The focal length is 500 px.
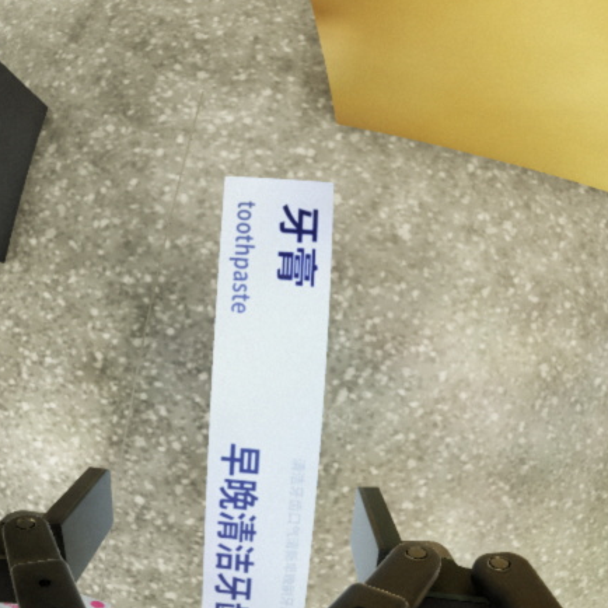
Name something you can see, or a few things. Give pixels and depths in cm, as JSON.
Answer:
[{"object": "box", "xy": [252, 493], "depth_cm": 21.1}]

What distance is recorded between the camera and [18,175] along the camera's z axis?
1.063ft

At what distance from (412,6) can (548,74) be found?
0.09 m

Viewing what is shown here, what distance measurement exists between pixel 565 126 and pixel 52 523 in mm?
342

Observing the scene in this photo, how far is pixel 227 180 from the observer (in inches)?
8.60

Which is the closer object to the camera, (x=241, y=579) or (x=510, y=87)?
(x=241, y=579)

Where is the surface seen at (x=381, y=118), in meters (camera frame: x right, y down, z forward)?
(0.057, -0.130, 0.334)

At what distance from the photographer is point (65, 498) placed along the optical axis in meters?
0.12

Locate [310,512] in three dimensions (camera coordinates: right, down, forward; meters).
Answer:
(0.004, 0.093, 0.212)

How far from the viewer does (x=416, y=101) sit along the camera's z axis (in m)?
0.30

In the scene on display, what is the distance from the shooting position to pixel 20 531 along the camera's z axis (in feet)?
0.30

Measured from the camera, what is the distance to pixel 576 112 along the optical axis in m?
0.26

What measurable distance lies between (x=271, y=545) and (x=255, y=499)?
0.02 m

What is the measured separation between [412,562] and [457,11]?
0.24 metres

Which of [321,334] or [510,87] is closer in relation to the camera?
[321,334]

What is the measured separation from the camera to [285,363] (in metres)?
0.21

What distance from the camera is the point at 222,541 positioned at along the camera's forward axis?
8.22 inches

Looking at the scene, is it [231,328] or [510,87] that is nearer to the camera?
[231,328]
